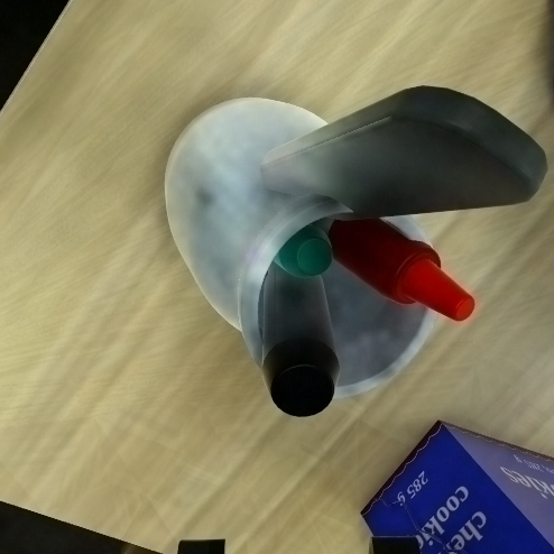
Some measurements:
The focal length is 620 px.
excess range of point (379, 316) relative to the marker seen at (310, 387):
41 mm.
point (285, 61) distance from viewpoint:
217 mm.
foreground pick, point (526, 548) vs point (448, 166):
Point (448, 166).
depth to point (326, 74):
222 mm.
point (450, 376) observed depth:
300 mm.
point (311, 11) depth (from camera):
212 mm.
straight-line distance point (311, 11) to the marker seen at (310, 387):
141 mm.
